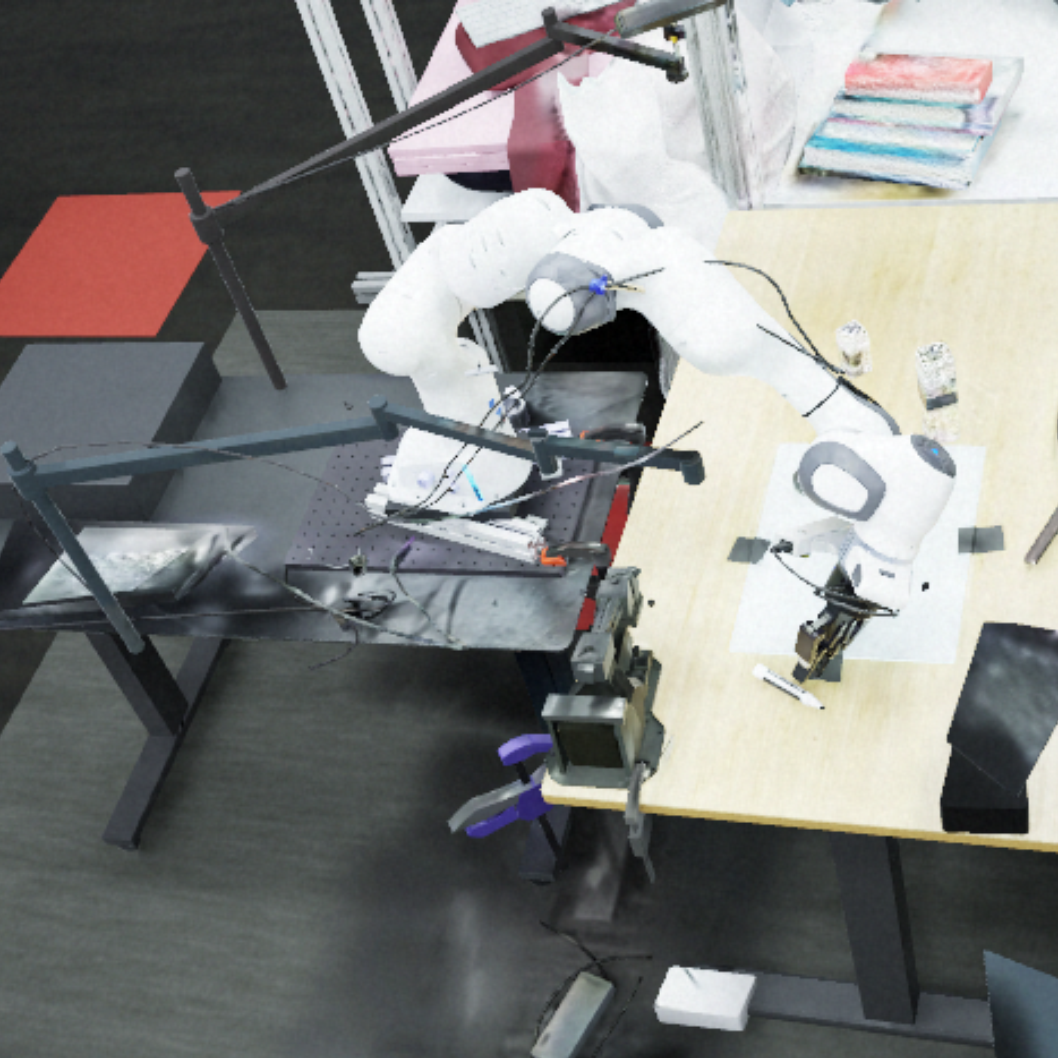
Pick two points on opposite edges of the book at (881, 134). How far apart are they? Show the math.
Physical span ~ 27.9 cm
Edge pixels: (820, 129), (976, 144)
Span in pixels = sqrt((976 - 820)**2 + (144 - 129)**2) = 157 px
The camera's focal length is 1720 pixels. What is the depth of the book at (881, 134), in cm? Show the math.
Depth = focal length * physical span / span in pixels = 1720 * 27.9 / 157 = 305.7 cm
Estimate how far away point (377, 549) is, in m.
2.639
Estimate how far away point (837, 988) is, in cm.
276.2
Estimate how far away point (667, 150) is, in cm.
300.7
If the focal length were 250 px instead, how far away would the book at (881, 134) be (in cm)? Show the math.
Depth = focal length * physical span / span in pixels = 250 * 27.9 / 157 = 44.4 cm
